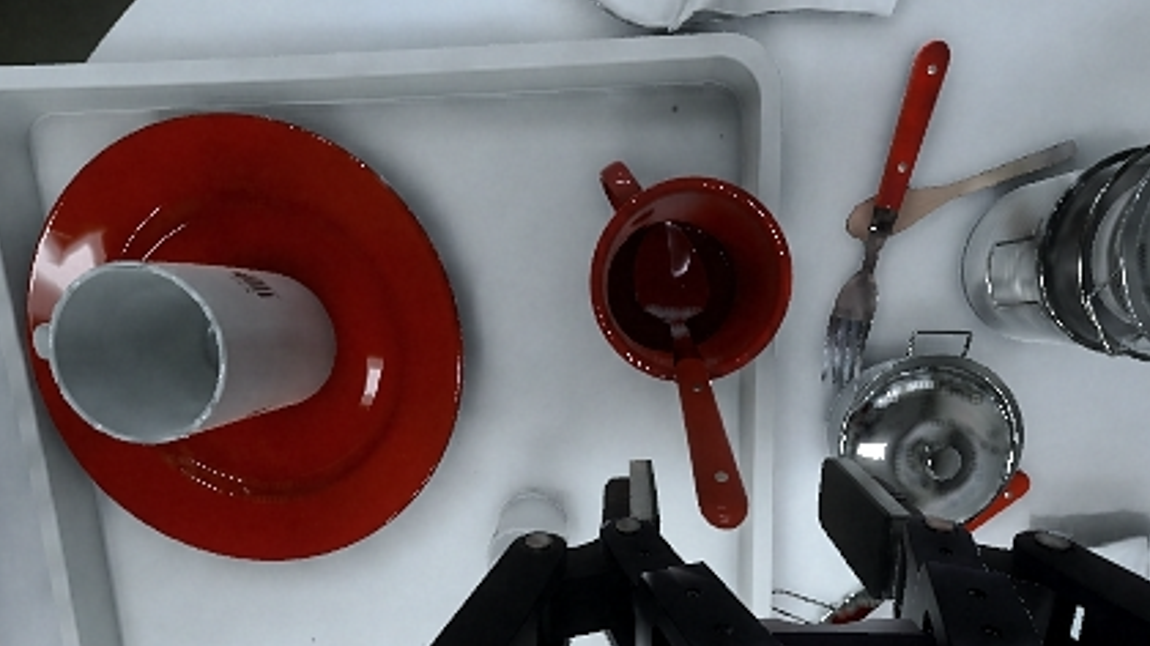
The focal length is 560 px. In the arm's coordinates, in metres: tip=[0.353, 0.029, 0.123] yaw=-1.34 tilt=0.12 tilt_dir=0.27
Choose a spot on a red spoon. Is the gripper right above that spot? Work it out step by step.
Red spoon: pixel (672, 296)
Going straight down, the gripper lands at: (707, 444)
Offset right in the image ~ -0.004 m
Offset up in the image ~ 0.056 m
Image right, in the arm's axes = (cos(yaw), sin(yaw)) = (cos(-1.34), sin(-1.34)) = (0.229, -0.973)
Image up, in the arm's axes = (-sin(yaw), cos(yaw)) = (0.973, 0.229)
Move = offset right * image right + offset up * image up = -0.004 * (0.229, -0.973) + 0.056 * (0.973, 0.229) = (0.054, 0.017) m
Goal = tip + move = (0.353, 0.029) + (0.054, 0.017) = (0.407, 0.046) m
Length of the move = sqrt(0.054**2 + 0.017**2) = 0.057 m
Lined up (within 0.02 m)? 0.057 >= 0.02, so no
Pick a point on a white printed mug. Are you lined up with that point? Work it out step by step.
White printed mug: pixel (228, 332)
Going straight down, the gripper lands at: (707, 444)
Offset right in the image ~ -0.206 m
Offset up in the image ~ 0.043 m
Image right, in the arm's axes = (cos(yaw), sin(yaw)) = (cos(-1.34), sin(-1.34)) = (0.229, -0.973)
Image up, in the arm's axes = (-sin(yaw), cos(yaw)) = (0.973, 0.229)
Move = offset right * image right + offset up * image up = -0.206 * (0.229, -0.973) + 0.043 * (0.973, 0.229) = (-0.005, 0.210) m
Goal = tip + move = (0.353, 0.029) + (-0.005, 0.210) = (0.348, 0.239) m
Length of the move = sqrt((-0.005)**2 + 0.210**2) = 0.210 m
Lined up (within 0.02 m)? 0.210 >= 0.02, so no
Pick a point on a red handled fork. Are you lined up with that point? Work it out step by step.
Red handled fork: pixel (910, 132)
Going straight down, the gripper lands at: (707, 444)
Offset right in the image ~ 0.125 m
Offset up in the image ~ 0.143 m
Image right, in the arm's axes = (cos(yaw), sin(yaw)) = (cos(-1.34), sin(-1.34)) = (0.229, -0.973)
Image up, in the arm's axes = (-sin(yaw), cos(yaw)) = (0.973, 0.229)
Move = offset right * image right + offset up * image up = 0.125 * (0.229, -0.973) + 0.143 * (0.973, 0.229) = (0.168, -0.089) m
Goal = tip + move = (0.353, 0.029) + (0.168, -0.089) = (0.521, -0.060) m
Length of the move = sqrt(0.168**2 + (-0.089)**2) = 0.190 m
Lined up (within 0.02 m)? 0.190 >= 0.02, so no
